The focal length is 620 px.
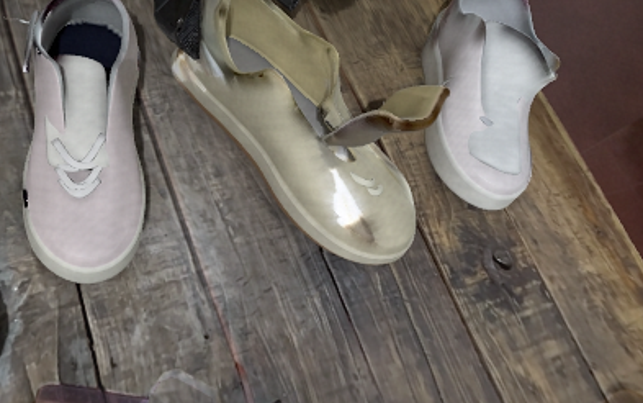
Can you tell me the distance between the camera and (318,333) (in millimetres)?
512

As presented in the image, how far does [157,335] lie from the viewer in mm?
470

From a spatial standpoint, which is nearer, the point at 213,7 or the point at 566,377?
the point at 213,7

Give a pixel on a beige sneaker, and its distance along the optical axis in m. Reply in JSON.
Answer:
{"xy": [251, 41], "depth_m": 0.605}

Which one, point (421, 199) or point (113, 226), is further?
point (421, 199)

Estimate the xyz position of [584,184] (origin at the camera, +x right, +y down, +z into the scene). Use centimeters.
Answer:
(28.2, -1.7, 69.3)

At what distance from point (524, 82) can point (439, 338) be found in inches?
9.74

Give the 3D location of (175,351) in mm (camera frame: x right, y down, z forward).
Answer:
(-112, 115, 468)

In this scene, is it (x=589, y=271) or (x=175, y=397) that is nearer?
(x=175, y=397)

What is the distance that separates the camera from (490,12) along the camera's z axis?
27.92 inches

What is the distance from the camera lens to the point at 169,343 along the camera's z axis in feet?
1.54

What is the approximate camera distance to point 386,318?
53.8 centimetres

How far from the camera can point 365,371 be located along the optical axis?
50.8 cm

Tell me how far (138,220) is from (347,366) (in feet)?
0.67

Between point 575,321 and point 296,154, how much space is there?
312 mm

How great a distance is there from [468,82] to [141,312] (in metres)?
0.36

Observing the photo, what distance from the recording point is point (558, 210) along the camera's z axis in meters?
0.66

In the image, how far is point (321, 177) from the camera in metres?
0.51
